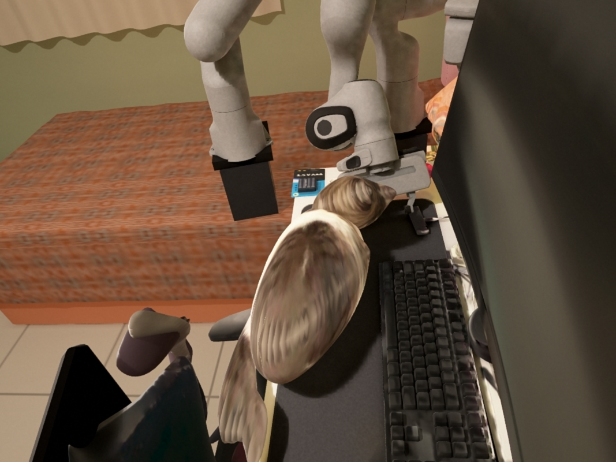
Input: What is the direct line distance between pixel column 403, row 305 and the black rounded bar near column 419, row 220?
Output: 25.2 centimeters.
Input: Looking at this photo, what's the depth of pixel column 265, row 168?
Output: 121.4 centimeters.
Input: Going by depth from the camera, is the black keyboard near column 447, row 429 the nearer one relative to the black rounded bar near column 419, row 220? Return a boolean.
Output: True
